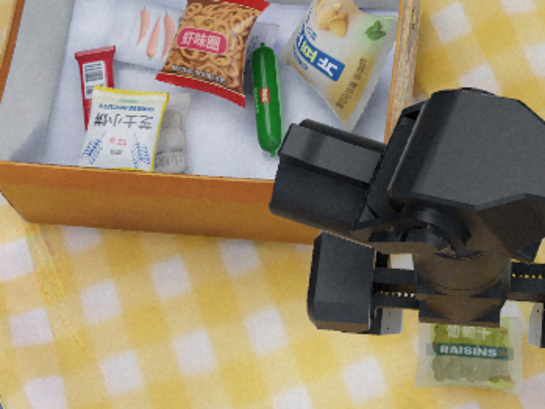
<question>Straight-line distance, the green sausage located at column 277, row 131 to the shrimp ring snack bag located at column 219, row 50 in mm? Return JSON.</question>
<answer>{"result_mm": 74}</answer>
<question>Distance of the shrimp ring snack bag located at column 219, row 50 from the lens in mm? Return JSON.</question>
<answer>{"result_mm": 1019}</answer>
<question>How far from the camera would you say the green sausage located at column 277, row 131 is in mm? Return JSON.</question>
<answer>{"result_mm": 1027}</answer>
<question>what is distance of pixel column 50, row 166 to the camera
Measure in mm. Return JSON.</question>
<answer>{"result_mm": 943}</answer>
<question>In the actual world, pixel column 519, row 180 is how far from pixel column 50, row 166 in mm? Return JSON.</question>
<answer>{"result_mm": 415}</answer>
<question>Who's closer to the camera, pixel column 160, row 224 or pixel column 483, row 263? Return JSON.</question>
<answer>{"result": "pixel column 483, row 263"}</answer>
